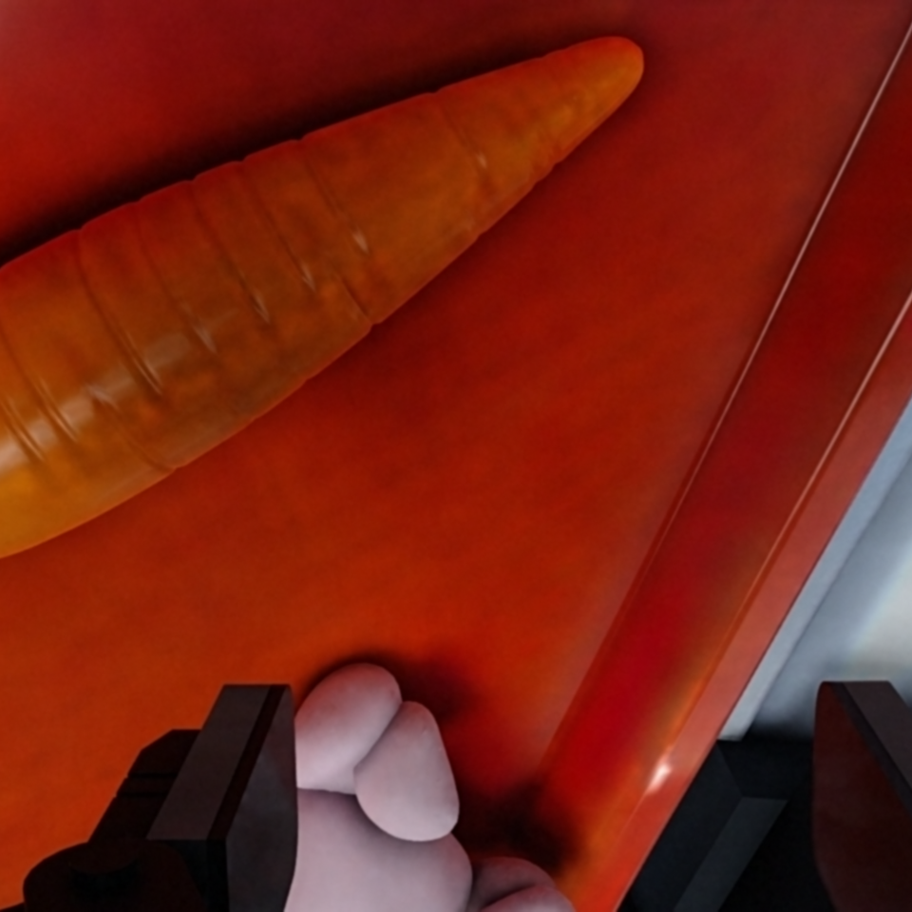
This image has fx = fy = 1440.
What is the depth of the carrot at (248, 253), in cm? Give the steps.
Real span ≈ 2.5 cm
Endpoints: (205, 172), (314, 375)
Apparent span = √((314 − 205)² + (375 − 172)²) = 230 px
Depth = focal length × real span ÷ apparent span = 1440 × 2.5 ÷ 230 = 15.7 cm
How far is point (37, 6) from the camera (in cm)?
15.6
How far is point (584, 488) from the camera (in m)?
0.21
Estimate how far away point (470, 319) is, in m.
0.19
